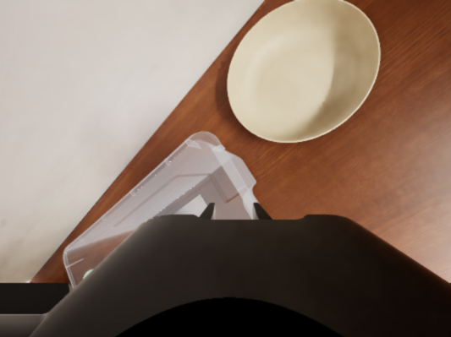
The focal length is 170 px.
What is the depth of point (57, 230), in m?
0.487
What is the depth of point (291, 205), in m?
0.290
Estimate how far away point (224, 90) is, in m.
0.334
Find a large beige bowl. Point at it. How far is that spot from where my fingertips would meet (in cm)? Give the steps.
Where the fingertips would meet: at (233, 208), depth: about 14.0 cm
Large beige bowl: at (308, 40), depth: about 26.8 cm
Ahead = object depth - fingertip depth = 26.8 - 14.0 = 12.8 cm
Right of the fingertips: about 12.3 cm
Down from the fingertips: about -24.0 cm
Distance = sqrt(ahead^2 + right^2 + down^2) = sqrt(12.8^2 + 12.3^2 + (-24.0)^2) = 29.9 cm
